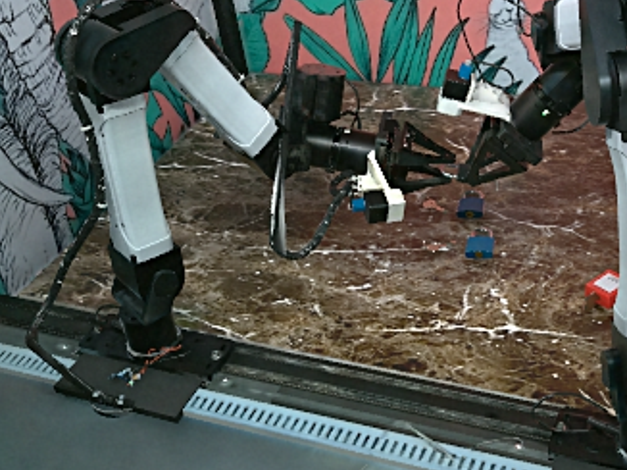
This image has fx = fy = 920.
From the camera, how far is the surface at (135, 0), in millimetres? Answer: Around 1005 mm
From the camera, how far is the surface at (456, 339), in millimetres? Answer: Around 1116 mm
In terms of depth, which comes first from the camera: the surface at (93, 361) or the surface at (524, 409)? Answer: The surface at (524, 409)
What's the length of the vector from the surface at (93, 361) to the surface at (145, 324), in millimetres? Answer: Around 122 mm
